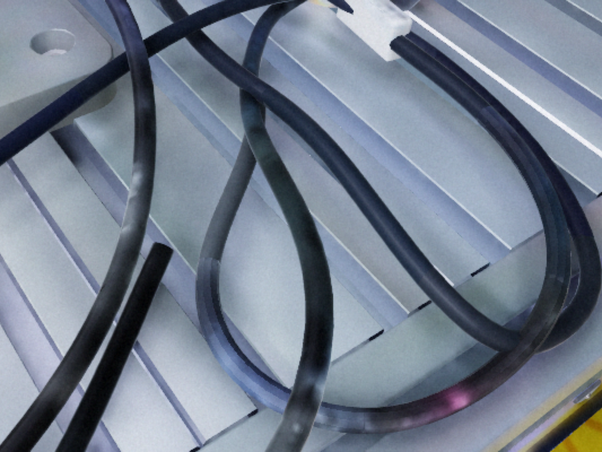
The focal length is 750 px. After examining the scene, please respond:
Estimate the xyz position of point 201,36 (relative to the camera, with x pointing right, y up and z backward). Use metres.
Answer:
(-0.033, 0.063, -0.251)

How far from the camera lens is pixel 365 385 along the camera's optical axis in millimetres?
185

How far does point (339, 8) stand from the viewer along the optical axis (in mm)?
268

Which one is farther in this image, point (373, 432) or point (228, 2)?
point (228, 2)

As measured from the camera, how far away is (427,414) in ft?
0.560

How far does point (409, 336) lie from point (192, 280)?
0.201ft

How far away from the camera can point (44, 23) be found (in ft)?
0.824

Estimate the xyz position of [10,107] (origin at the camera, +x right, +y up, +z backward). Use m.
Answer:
(-0.087, 0.035, -0.225)

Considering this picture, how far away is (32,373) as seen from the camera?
0.194 metres

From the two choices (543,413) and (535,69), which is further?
(535,69)

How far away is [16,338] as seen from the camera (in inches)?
7.88

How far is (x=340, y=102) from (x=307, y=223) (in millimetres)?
97

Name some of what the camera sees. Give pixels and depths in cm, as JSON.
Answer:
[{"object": "thin cable", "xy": [33, 132], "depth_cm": 20.8}, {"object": "looped cable", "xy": [498, 368], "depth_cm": 17.6}]

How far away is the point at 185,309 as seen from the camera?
0.687 feet

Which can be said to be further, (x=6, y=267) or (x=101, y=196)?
(x=101, y=196)

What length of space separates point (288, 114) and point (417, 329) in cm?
7.0

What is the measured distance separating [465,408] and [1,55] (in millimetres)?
176

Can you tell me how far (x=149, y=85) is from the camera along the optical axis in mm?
215
